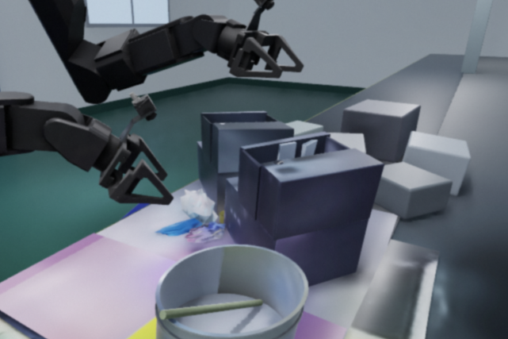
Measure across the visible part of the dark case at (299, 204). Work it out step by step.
Physical span ≈ 20.4 cm
Edges: (225, 185), (367, 222)
Span in the image = √((367 - 225)² + (222 - 185)²) = 147 px
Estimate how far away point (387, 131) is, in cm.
91.5
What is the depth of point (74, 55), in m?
0.861
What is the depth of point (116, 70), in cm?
84.0
